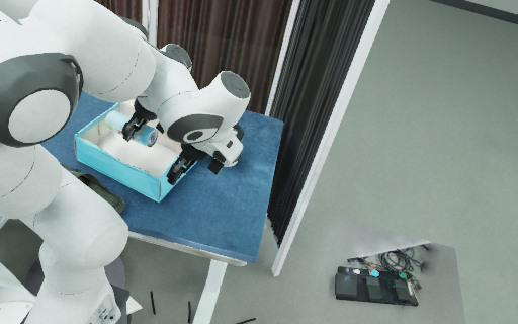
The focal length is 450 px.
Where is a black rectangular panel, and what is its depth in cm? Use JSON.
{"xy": [365, 286], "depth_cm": 202.0}
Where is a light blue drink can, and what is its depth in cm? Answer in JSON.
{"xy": [151, 135], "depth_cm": 124.0}
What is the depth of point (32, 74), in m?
0.444
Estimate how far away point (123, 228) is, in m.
0.738
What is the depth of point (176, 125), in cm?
81.7
